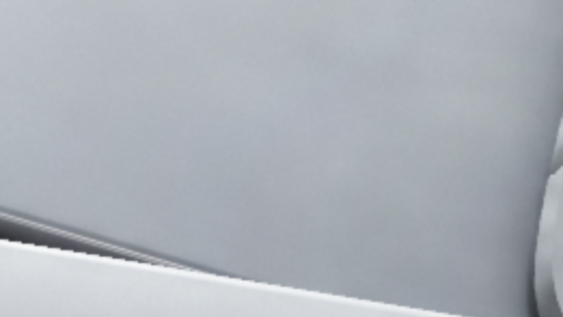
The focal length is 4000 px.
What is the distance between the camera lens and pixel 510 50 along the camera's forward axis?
1.750ft

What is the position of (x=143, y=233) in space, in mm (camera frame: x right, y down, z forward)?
(-16, 9, 475)

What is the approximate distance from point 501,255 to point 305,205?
0.082 ft

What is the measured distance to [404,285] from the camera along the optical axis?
479 millimetres

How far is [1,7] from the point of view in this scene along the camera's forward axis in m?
0.511

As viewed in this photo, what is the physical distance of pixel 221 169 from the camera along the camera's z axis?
19.34 inches

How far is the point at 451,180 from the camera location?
0.502 m

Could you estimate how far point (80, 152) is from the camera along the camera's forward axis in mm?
487

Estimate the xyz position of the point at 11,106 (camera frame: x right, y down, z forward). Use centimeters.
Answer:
(-3.3, -0.6, 49.2)

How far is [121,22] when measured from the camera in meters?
0.515

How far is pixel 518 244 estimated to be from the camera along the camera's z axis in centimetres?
49.3

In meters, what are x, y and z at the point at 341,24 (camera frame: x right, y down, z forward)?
(0.008, -0.018, 0.528)

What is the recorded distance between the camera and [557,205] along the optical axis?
19.36 inches
